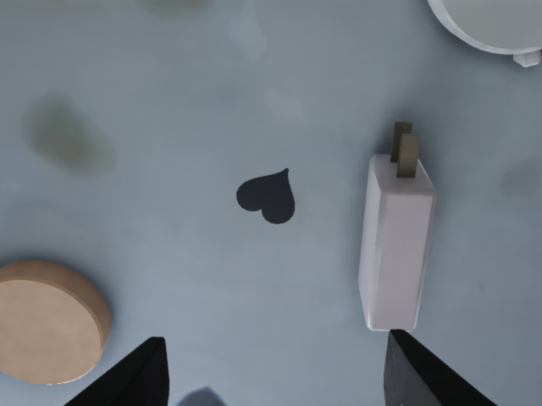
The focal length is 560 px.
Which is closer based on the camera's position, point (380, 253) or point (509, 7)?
point (509, 7)

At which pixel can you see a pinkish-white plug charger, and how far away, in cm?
(383, 266), 18.8 cm

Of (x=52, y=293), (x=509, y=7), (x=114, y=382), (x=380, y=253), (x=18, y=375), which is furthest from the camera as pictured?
(x=18, y=375)

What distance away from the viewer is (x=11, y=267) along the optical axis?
0.225m

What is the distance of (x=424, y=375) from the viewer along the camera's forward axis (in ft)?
0.277

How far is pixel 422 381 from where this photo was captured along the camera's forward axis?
3.30 inches

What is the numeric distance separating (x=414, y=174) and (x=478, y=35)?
47 mm

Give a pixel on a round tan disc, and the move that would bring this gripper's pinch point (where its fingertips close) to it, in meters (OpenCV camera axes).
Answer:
(56, 350), offset (-0.091, 0.031, 0.121)

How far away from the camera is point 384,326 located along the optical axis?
0.655 feet

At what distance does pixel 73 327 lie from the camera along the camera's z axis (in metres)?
0.228

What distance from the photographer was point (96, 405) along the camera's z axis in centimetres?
7.9

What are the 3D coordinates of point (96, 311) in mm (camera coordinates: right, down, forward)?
(-71, 44, 227)

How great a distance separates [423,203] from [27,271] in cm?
15.4

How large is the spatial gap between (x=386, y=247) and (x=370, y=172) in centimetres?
3.0

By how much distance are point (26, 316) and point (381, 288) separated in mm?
142

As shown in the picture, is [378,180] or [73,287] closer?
[378,180]

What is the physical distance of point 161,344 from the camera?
0.107 metres

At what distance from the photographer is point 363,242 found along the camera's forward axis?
214 mm

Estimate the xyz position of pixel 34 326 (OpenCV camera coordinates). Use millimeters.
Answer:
(-97, 51, 228)
